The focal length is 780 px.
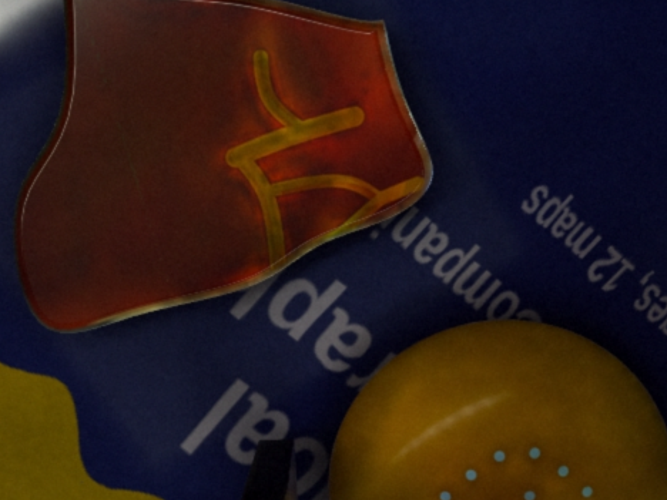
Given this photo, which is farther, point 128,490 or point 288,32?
point 128,490

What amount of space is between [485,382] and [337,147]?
0.050m

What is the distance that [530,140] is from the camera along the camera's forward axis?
0.151 metres

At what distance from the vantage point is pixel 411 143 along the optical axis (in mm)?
137

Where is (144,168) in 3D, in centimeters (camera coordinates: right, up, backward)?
(-3.3, 1.4, -13.8)

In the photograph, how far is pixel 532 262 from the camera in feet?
0.508

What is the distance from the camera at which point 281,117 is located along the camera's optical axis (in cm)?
13.6

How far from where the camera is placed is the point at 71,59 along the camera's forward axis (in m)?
0.134

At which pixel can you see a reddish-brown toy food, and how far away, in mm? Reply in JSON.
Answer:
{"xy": [254, 107], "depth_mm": 136}

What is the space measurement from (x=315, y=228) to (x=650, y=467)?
0.250ft

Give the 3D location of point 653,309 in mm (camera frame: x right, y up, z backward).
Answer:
(64, -12, -157)

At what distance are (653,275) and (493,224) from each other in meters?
0.034

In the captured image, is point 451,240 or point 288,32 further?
point 451,240

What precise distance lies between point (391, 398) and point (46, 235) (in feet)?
0.228

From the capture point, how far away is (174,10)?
0.133m

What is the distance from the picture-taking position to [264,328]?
0.157 m

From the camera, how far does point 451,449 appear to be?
0.141 m

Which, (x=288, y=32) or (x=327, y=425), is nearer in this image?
(x=288, y=32)
